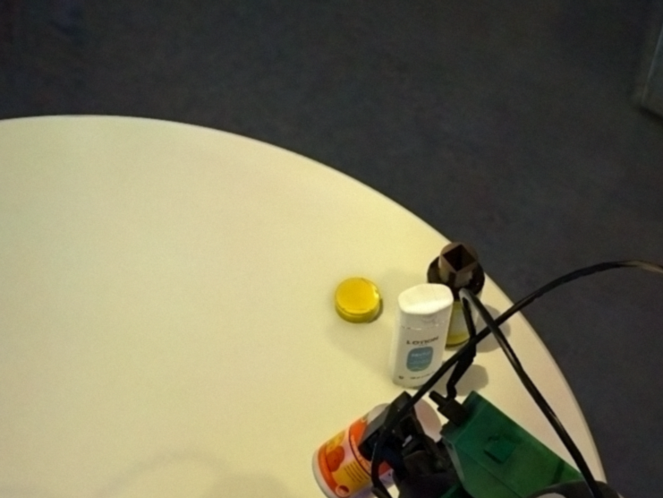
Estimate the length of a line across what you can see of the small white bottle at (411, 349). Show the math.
Real size ≈ 4.7 cm
Edges: (391, 347), (443, 354)
Apparent size = √((443 − 391)² + (354 − 347)²) = 52 px
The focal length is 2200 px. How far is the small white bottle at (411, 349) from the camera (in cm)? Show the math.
Depth = focal length × real size / apparent size = 2200 × 4.7 / 52 = 198.8 cm
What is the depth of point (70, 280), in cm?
194.6
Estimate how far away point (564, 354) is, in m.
3.233
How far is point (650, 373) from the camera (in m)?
3.231
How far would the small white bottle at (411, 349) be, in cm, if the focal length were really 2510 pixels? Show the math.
Depth = focal length × real size / apparent size = 2510 × 4.7 / 52 = 226.9 cm
